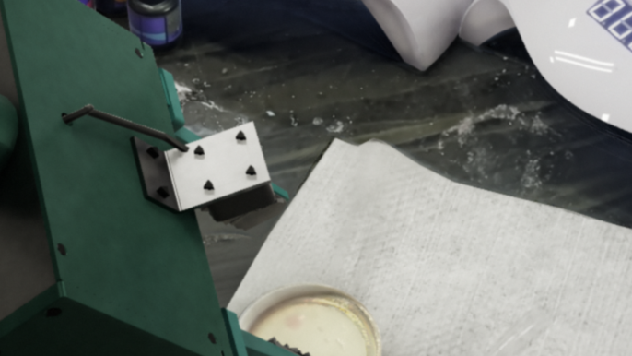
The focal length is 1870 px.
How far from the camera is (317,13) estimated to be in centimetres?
91.5

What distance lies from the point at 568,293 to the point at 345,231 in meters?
0.10

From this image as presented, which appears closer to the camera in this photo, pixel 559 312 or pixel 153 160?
pixel 153 160

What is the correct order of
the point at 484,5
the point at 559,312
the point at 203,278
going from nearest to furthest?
the point at 203,278
the point at 559,312
the point at 484,5

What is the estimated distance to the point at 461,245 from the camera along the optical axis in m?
0.83

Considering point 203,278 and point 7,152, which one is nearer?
point 7,152

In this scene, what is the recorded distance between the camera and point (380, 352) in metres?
0.78

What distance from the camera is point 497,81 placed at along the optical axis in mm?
889

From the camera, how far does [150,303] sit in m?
0.62

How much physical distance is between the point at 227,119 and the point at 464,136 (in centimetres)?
11.1

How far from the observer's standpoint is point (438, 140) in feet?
2.84

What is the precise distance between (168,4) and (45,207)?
0.970ft

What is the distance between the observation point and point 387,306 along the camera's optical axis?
80.8 cm

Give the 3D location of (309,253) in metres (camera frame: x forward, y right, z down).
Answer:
(0.826, -0.003, 0.033)

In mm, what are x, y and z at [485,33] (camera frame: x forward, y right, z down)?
(887, 80, -68)

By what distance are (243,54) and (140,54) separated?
0.19 m

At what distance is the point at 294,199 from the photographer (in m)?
0.84

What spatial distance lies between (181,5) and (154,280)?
0.31 meters

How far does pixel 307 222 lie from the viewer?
0.84 meters

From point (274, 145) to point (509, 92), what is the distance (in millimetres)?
115

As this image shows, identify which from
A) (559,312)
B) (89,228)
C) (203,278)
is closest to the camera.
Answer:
(89,228)

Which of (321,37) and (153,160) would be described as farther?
(321,37)

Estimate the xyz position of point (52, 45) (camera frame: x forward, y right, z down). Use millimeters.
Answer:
(659, -93, -47)
